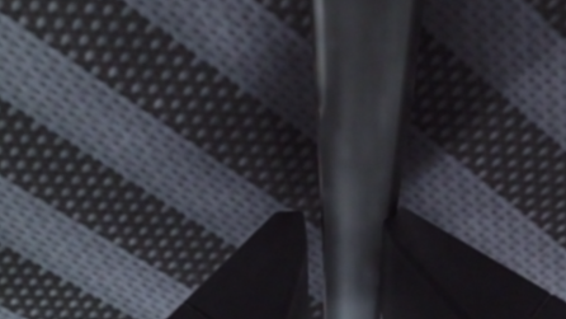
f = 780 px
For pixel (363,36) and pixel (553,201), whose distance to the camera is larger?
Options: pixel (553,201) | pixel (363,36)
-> pixel (553,201)
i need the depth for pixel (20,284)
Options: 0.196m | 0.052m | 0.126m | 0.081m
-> 0.126m
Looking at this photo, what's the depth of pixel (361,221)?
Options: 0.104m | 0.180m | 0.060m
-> 0.104m
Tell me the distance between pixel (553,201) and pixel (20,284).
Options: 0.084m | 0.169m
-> 0.084m
